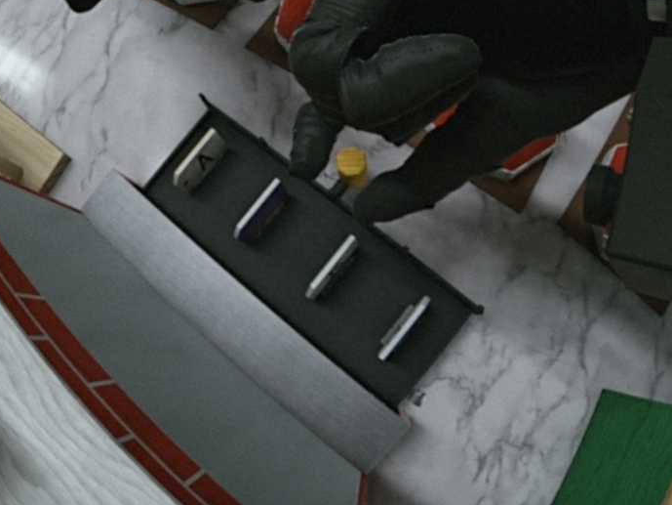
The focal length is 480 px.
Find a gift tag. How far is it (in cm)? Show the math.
Pixel: (264, 208)
Edge pixels: (238, 240), (283, 185)
Span in the image = sqrt((283 - 238)^2 + (240 - 185)^2) = 71 px
Real span: about 4.8 cm
Depth = focal length * real span / span in the image = 480 * 4.8 / 71 = 32.5 cm
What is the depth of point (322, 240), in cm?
34.0
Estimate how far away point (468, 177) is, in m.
0.167
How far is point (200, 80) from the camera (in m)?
0.401
